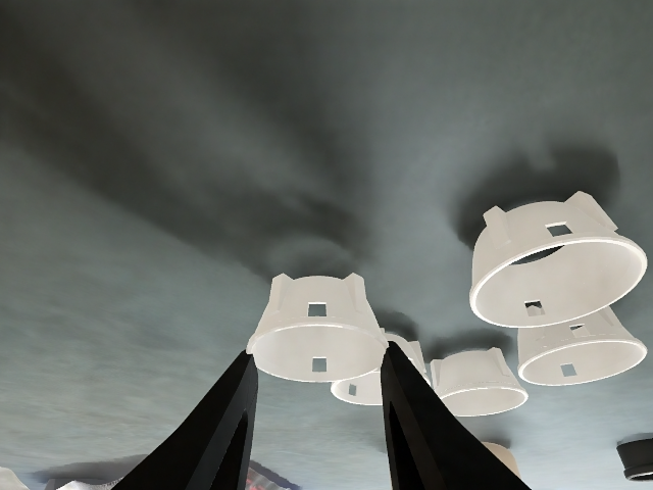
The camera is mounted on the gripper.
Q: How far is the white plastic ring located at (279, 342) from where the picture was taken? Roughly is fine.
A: 11 centimeters
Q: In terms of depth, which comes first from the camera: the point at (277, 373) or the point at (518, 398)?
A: the point at (277, 373)
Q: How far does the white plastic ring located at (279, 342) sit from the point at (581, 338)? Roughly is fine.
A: 9 centimeters
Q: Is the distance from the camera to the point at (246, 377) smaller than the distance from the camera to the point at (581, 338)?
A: yes
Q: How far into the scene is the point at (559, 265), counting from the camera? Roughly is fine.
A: 10 centimeters
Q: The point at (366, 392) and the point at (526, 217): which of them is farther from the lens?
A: the point at (366, 392)
